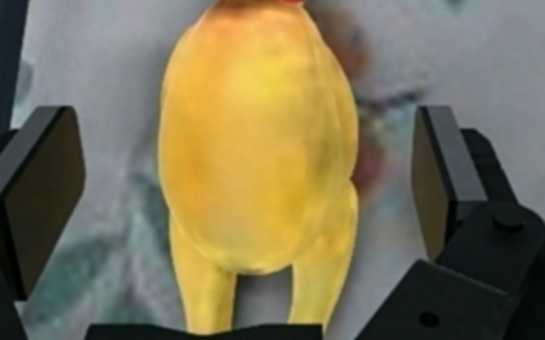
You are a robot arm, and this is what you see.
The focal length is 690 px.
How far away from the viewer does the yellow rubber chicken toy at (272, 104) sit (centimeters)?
14.8 cm
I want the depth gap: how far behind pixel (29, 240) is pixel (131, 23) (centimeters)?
5.2 cm
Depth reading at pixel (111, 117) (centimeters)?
18.8 cm
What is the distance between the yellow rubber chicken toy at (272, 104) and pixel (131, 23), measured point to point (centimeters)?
5.7 cm
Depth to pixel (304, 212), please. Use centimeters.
15.6 cm
